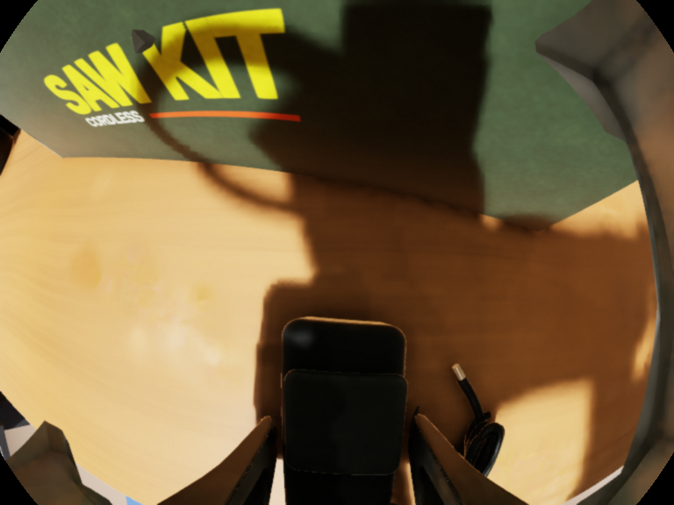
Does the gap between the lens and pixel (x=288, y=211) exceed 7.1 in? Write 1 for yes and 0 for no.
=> 0
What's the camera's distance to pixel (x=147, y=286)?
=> 4 in
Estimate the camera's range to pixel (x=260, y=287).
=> 4 in
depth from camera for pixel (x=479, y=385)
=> 4 in
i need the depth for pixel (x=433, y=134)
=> 3 in
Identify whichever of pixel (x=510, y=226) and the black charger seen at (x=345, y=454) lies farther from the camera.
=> pixel (x=510, y=226)
